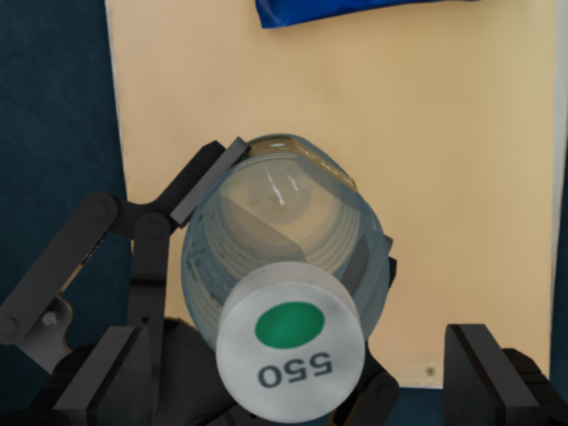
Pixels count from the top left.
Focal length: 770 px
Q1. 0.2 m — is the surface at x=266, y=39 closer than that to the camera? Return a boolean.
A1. false

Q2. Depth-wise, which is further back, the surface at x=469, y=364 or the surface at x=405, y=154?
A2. the surface at x=405, y=154

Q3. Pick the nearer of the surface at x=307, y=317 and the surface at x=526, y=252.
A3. the surface at x=307, y=317

